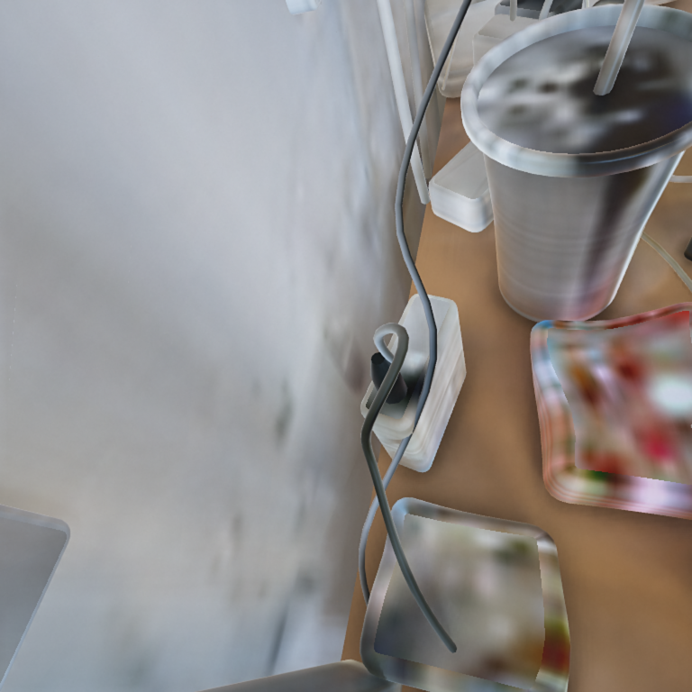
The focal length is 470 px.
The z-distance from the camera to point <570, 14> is 18.7 centimetres.
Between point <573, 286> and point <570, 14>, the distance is 11.0 centimetres.
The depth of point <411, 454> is 20.7 centimetres.
